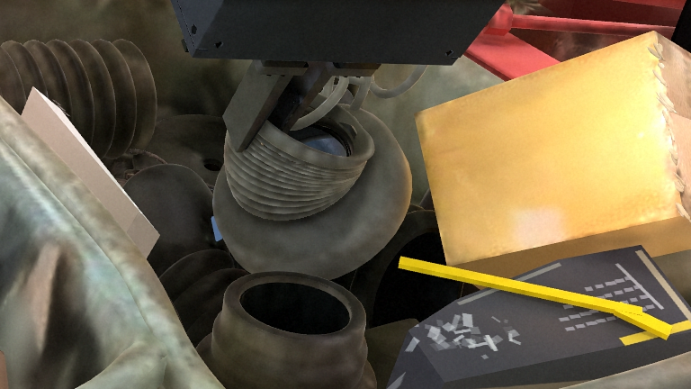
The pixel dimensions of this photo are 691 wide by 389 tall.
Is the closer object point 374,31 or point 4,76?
point 374,31

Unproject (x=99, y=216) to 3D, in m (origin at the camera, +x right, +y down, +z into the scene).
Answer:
(-0.122, 0.011, 0.649)

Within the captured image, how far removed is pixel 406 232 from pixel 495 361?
150mm

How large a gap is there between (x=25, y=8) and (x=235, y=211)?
1.010 feet

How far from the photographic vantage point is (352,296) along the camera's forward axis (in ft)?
2.275

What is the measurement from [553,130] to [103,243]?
0.917ft

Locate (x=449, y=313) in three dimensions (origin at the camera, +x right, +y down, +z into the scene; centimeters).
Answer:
(5.4, 6.2, 68.4)

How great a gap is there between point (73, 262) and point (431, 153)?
259 mm

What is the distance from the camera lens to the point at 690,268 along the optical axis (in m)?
0.815

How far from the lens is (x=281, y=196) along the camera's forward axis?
719mm

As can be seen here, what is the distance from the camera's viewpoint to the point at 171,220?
2.606 ft

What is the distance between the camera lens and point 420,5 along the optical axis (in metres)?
0.638

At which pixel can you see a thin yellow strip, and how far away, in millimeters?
(526, 288), 707 millimeters

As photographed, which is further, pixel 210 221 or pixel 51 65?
pixel 51 65

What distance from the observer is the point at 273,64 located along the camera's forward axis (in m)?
0.642

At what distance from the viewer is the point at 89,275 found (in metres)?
0.610

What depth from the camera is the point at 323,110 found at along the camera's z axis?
75.4cm

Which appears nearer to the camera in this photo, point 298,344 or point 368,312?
point 298,344
